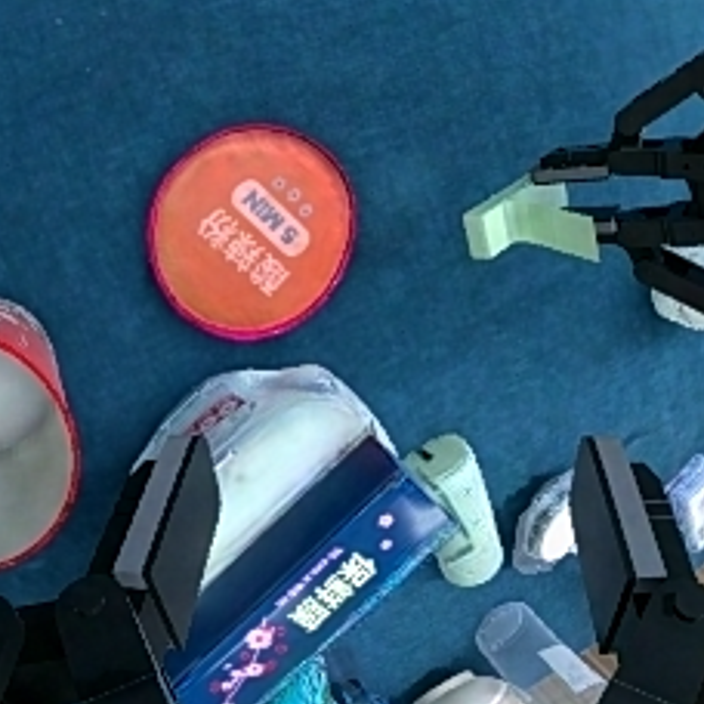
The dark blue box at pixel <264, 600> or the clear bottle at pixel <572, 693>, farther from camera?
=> The clear bottle.
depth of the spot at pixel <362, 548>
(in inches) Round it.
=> That's 11 inches.
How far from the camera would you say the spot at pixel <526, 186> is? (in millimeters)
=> It's 298 millimeters away.
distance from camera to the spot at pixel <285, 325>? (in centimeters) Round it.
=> Close to 40 centimeters.
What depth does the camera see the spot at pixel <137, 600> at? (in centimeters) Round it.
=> That's 10 centimeters.
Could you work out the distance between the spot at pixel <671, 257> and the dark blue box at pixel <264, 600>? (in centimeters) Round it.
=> roughly 24 centimeters
